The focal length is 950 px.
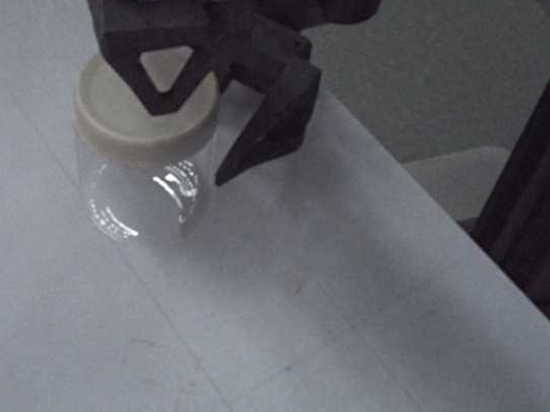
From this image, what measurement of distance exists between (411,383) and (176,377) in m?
0.136

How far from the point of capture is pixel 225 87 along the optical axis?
63.1 cm

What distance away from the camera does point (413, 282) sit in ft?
1.972

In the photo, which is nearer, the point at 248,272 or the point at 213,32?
the point at 213,32

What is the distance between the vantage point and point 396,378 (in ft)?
1.847

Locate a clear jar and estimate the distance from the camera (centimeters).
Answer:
(123, 217), 55.8 centimeters

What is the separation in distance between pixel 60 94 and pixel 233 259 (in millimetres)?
176

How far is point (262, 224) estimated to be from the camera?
2.010 feet

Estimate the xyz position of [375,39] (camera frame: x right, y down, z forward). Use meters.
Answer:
(0.173, -0.288, 1.647)

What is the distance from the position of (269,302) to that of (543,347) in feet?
0.546

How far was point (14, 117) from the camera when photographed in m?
0.638

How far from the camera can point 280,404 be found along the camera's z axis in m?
0.545

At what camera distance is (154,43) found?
0.393 meters

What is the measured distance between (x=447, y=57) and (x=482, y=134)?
0.170m

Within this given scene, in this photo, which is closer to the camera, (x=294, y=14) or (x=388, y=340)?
(x=388, y=340)

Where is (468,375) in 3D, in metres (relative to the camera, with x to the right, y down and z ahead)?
(0.113, 0.099, 0.569)

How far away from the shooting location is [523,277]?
0.994m

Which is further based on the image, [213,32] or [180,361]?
[180,361]
